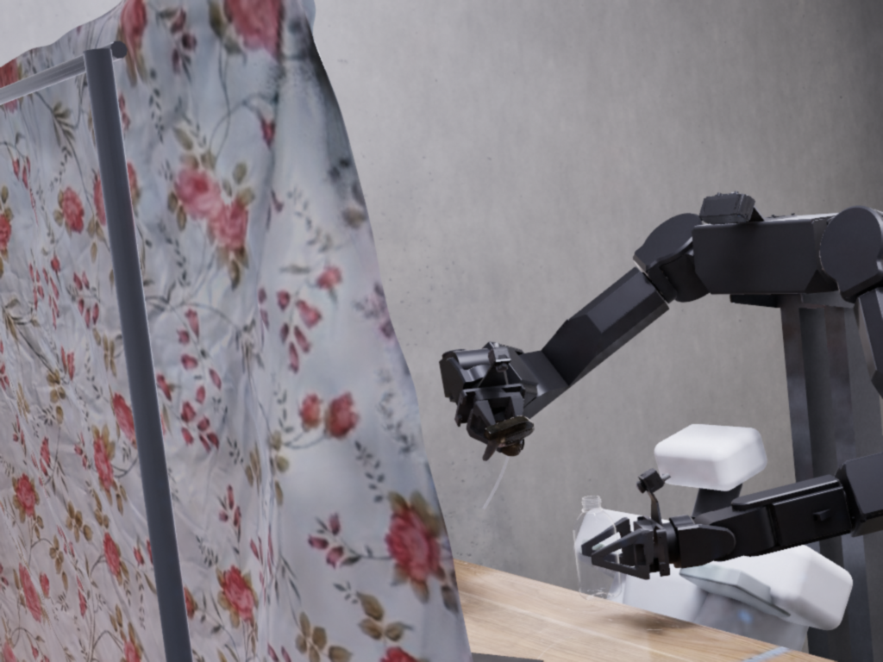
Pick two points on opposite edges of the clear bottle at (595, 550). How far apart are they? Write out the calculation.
Actual size ≈ 14.3 cm
Endpoints: (590, 495), (601, 600)
Size in the image = sqrt((601 - 590)^2 + (600 - 495)^2) = 106 px
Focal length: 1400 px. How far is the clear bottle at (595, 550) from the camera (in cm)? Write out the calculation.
Depth = focal length * actual size / size in the image = 1400 * 14.3 / 106 = 188.9 cm
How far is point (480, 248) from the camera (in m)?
3.095
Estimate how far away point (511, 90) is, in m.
3.139
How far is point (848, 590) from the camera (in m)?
2.264
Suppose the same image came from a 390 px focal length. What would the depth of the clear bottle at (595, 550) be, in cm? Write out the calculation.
Depth = focal length * actual size / size in the image = 390 * 14.3 / 106 = 52.6 cm
